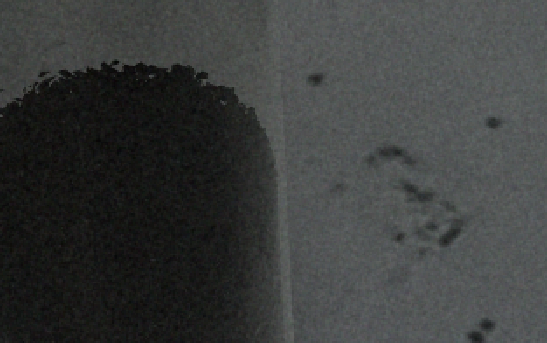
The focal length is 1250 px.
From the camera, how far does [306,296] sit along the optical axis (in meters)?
0.294

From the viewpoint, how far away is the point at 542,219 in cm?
30.7

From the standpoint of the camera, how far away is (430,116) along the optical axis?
33.2cm

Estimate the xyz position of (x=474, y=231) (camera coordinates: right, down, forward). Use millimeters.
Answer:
(48, 15, 305)

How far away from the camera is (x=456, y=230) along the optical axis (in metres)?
0.306

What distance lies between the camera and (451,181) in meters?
0.317

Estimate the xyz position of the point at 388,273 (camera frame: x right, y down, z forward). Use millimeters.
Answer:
(27, 24, 298)

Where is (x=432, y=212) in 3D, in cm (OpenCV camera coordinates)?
(3.9, 1.0, 31.0)

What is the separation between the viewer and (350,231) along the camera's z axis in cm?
30.7

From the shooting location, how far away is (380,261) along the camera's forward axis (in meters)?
0.300

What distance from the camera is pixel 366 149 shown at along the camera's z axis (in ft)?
1.067

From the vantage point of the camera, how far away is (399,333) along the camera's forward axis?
0.286 meters
